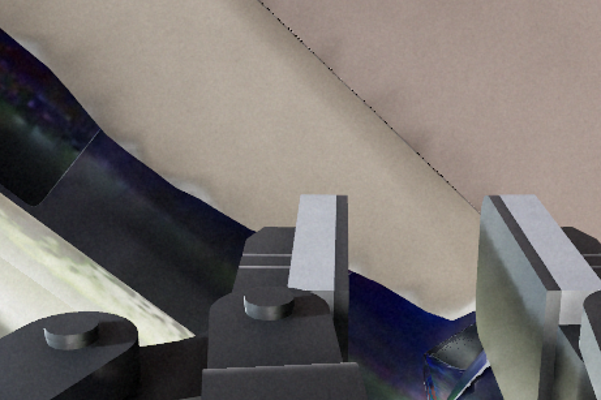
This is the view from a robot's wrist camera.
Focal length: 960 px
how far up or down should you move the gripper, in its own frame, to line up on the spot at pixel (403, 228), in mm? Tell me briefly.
Move the gripper 72 mm down.
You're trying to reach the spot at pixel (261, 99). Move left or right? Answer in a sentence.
Compared with the jaws, the spot at pixel (261, 99) is off to the left.
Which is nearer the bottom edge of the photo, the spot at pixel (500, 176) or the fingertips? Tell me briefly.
The fingertips are nearer the bottom of the photo than the spot at pixel (500, 176).
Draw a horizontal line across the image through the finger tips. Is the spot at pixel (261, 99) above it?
Yes.
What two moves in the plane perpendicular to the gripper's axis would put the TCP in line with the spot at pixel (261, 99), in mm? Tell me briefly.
You'd move 34 mm left and 20 mm down.
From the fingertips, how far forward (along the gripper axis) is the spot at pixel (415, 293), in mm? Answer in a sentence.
Ignoring sideways offset, the spot at pixel (415, 293) is ahead of the fingertips along the tool axis by 238 mm.
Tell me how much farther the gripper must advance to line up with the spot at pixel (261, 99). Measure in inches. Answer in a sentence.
The spot at pixel (261, 99) lies ahead of the gripper tips, along the gripper axis, by 8.2 in.
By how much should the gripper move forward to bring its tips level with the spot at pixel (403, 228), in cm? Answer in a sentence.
In the pointing direction, the distance still to close between the jaws and the spot at pixel (403, 228) is 21.8 cm.
